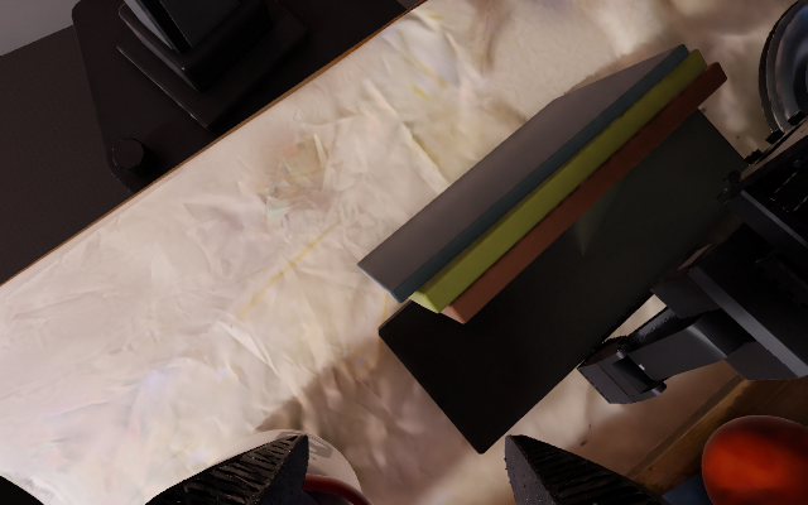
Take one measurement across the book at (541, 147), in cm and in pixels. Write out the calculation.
Real size ≈ 20.5 cm
Edges: (377, 284), (649, 58)
Apparent size = sqrt((649 - 377)^2 + (284 - 58)^2) = 354 px
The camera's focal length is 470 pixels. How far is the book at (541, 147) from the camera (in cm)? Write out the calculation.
Depth = focal length * real size / apparent size = 470 * 20.5 / 354 = 27.2 cm
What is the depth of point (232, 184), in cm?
35.6
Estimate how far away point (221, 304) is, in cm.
34.4
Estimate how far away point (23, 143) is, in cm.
108.1
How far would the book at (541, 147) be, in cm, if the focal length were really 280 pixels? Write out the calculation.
Depth = focal length * real size / apparent size = 280 * 20.5 / 354 = 16.2 cm
